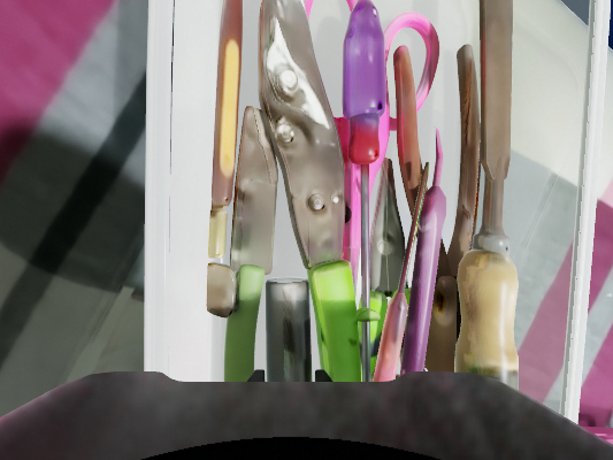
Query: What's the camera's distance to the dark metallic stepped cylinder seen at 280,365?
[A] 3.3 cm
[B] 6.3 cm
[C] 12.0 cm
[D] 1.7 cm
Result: [C] 12.0 cm
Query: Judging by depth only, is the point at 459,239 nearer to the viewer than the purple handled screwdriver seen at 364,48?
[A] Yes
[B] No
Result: [B] No
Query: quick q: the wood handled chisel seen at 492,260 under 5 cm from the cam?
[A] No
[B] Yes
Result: [A] No
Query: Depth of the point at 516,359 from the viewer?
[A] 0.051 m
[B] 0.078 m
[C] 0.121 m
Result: [C] 0.121 m
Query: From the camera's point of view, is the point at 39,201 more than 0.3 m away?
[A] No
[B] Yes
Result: [A] No
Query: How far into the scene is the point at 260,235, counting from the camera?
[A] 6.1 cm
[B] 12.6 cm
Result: [B] 12.6 cm
